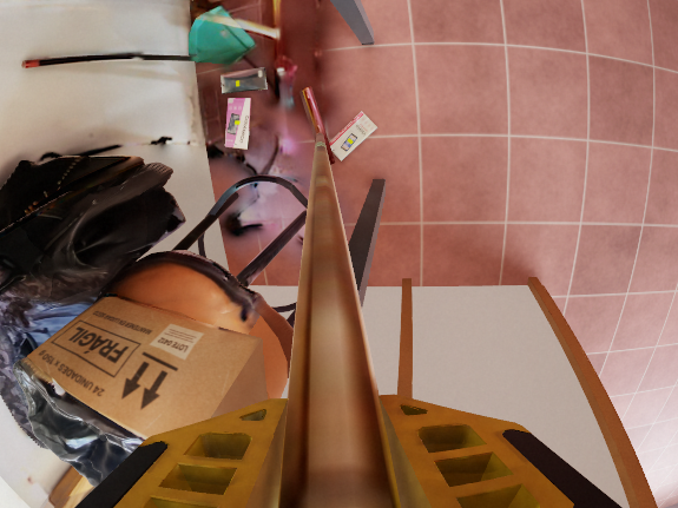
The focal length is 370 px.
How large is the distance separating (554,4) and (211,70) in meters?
1.236

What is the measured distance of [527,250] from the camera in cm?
124.5

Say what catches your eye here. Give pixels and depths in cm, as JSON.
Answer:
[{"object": "stool", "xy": [193, 275], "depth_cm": 61.6}, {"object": "black plastic bag", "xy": [53, 421], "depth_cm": 38.7}, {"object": "dustpan", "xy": [230, 41], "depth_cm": 108.0}, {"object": "cardboard box", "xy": [92, 355], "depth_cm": 42.7}]

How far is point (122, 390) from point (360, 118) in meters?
1.053

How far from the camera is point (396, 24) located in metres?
1.020

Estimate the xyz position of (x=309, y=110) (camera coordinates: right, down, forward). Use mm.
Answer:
(-93, -465, 1119)

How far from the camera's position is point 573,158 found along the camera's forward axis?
3.550 feet

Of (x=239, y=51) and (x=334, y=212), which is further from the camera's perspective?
(x=239, y=51)

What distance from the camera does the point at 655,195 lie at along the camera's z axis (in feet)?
3.451

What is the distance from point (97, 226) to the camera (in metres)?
0.475

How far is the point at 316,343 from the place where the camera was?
9.2 centimetres

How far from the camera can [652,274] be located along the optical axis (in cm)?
117.0

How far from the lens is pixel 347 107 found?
3.808 ft

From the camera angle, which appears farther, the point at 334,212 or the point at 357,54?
the point at 357,54

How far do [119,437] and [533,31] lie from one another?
4.773 ft

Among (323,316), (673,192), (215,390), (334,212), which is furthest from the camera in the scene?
(673,192)

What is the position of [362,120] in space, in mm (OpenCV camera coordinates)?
(80, -444, 1166)

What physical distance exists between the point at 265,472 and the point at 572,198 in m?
1.403
